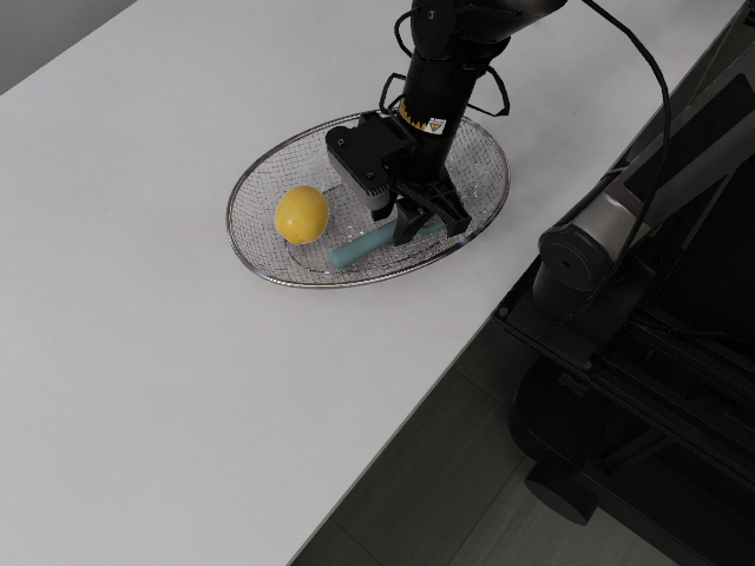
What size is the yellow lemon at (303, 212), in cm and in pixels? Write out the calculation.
Actual size ≈ 6.3 cm
Endpoints: (285, 238), (319, 192)
Size in the image = √((319 − 285)² + (238 − 192)²) = 57 px
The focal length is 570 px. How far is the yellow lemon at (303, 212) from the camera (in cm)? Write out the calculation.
Distance from the camera = focal length × actual size ÷ size in the image = 570 × 6.3 ÷ 57 = 63.0 cm
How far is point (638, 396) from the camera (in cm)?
54.3
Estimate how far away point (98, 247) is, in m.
0.677
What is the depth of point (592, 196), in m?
0.461
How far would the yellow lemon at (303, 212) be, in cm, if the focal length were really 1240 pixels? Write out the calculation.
Distance from the camera = focal length × actual size ÷ size in the image = 1240 × 6.3 ÷ 57 = 137.1 cm
